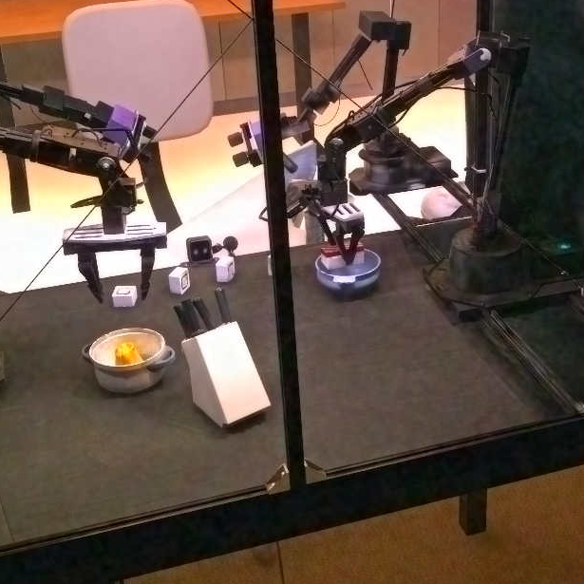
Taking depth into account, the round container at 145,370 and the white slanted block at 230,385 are 0.17 meters apart.
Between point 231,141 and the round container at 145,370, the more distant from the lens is point 231,141.
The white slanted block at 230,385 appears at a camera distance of 1.52 meters.
